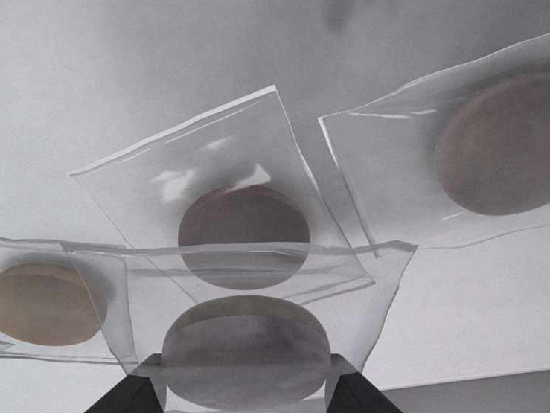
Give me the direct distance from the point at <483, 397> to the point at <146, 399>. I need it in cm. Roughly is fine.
22 centimetres
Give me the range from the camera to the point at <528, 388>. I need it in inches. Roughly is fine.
9 inches
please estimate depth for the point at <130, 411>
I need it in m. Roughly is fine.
0.08 metres
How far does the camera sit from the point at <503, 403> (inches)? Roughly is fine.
9 inches
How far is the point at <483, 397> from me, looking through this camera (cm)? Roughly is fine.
24 centimetres
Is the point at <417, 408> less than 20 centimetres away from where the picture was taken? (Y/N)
N
